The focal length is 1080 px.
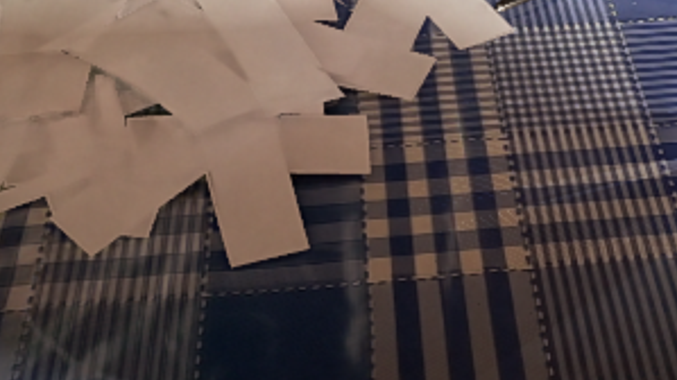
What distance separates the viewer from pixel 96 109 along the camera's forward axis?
1.583 ft

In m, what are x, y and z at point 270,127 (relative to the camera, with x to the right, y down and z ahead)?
(-0.028, -0.026, 0.462)

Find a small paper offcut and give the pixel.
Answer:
(53, 82)

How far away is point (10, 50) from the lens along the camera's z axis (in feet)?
1.71

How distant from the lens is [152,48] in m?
0.49

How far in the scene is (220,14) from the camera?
0.51 metres

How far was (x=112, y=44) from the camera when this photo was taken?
1.637 feet

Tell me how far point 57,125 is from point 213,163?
7.7 cm

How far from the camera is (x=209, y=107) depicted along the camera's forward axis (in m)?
0.47

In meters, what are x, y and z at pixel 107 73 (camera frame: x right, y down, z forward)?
(-0.102, -0.052, 0.496)

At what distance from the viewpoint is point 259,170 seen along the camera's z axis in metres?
0.45

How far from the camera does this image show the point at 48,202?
1.487 ft

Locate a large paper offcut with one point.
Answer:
(238, 3)

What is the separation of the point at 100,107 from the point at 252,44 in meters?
0.07
